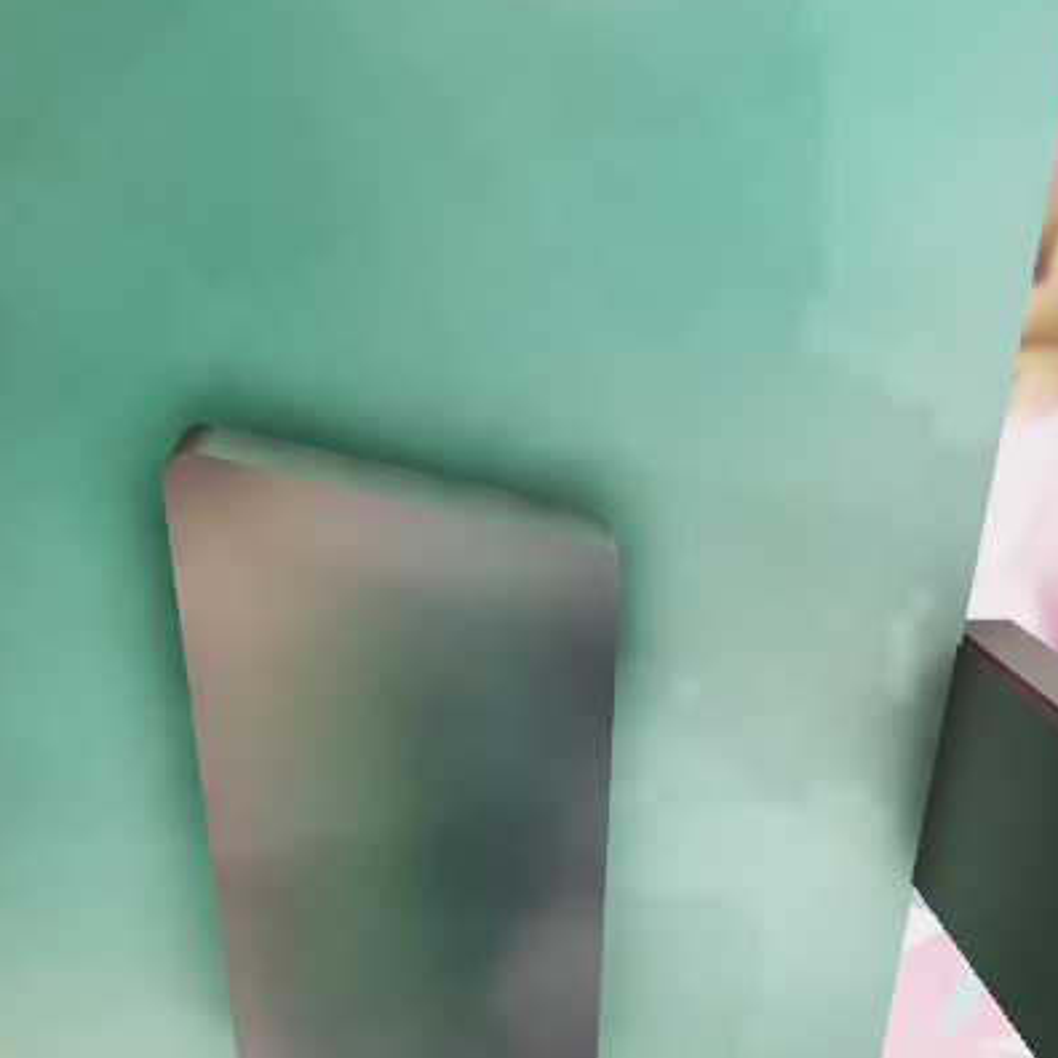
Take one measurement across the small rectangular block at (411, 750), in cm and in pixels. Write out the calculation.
True size ≈ 3.0 cm
Edge pixels: (197, 750), (611, 750)
Size in the image = 611 - 197 = 414 px
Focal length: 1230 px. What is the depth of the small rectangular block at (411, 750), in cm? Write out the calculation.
Distance = focal length · true size / size in the image = 1230 · 3.0 / 414 = 8.9 cm
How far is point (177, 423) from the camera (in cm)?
8.3
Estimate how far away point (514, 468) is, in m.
0.085
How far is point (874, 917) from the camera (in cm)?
10.1
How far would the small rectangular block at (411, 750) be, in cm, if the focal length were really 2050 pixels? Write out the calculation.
Distance = focal length · true size / size in the image = 2050 · 3.0 / 414 = 14.9 cm
